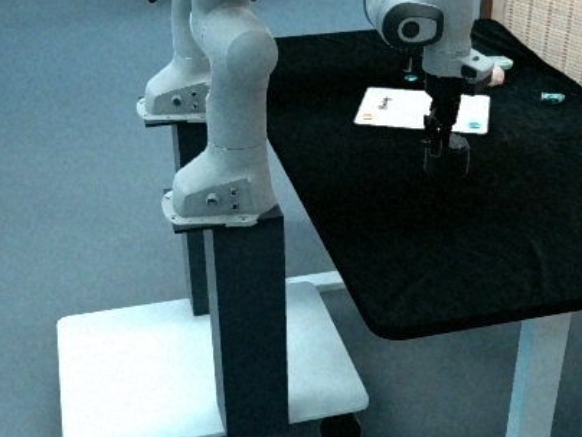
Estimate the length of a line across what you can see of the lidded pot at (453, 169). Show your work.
Actual size ≈ 8.7 cm
Edge pixels: (424, 160), (467, 160)
Size in pixels = 467 − 424 = 43 px
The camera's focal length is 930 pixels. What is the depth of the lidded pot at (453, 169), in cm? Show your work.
Depth = focal length × actual size ÷ size in pixels = 930 × 8.7 ÷ 43 = 188.2 cm
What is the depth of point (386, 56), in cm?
253.7
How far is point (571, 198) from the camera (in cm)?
185.1
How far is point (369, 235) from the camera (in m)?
1.721
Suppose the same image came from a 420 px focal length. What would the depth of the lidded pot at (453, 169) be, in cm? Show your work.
Depth = focal length × actual size ÷ size in pixels = 420 × 8.7 ÷ 43 = 85.0 cm
